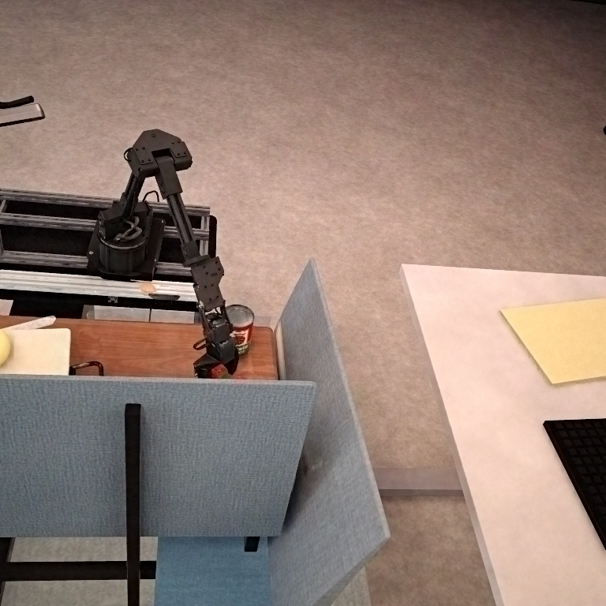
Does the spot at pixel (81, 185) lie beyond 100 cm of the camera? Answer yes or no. Yes.
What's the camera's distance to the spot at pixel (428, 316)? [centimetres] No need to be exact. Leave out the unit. 148
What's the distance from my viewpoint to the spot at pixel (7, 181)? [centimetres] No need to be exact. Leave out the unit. 280
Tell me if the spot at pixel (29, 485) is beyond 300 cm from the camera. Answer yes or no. No.
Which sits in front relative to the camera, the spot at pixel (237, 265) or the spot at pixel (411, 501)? spot at pixel (411, 501)
